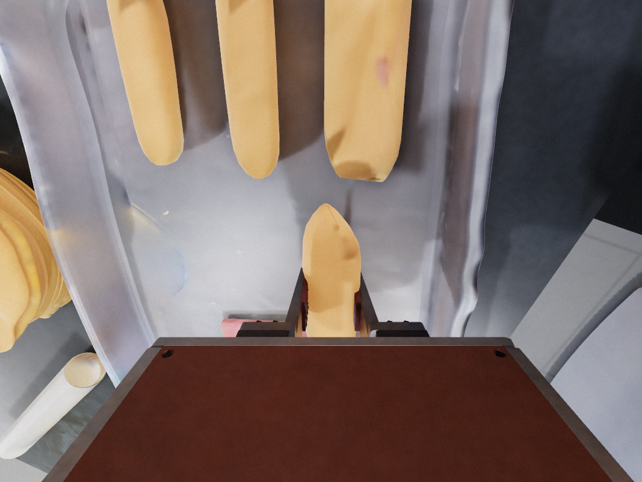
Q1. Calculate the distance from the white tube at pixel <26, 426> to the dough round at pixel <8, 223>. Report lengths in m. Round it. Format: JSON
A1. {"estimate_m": 0.34}

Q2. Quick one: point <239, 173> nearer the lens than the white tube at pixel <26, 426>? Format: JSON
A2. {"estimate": true}

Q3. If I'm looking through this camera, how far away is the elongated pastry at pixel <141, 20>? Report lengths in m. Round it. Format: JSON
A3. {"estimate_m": 0.18}

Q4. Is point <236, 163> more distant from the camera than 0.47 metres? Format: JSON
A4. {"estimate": false}

